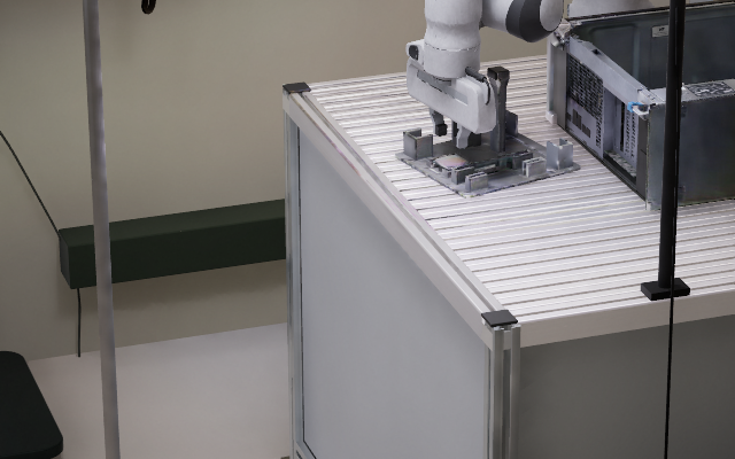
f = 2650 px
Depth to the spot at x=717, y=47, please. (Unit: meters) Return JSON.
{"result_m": 4.44}

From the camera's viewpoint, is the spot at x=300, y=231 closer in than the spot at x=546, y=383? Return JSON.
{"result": false}

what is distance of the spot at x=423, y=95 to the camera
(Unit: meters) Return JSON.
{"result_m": 4.18}

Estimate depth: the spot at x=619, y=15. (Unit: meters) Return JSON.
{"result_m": 4.35}

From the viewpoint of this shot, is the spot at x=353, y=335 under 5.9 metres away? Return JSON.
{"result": true}

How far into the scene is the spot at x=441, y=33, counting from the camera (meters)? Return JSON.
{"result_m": 4.06}

